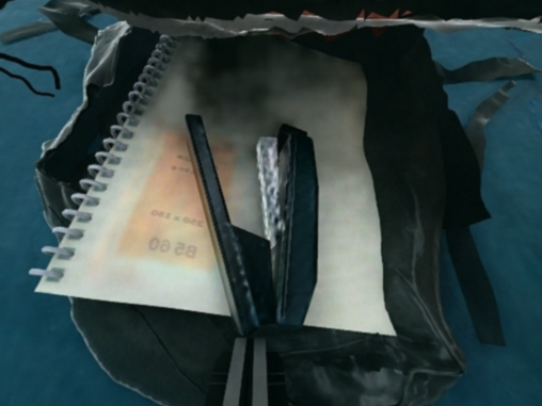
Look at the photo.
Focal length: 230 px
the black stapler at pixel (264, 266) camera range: 10.3 cm
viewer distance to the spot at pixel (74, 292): 9.7 cm
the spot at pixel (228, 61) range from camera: 19.0 cm
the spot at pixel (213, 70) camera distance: 18.1 cm
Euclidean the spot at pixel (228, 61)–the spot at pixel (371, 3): 15.6 cm
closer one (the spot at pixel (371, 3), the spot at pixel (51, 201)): the spot at pixel (371, 3)
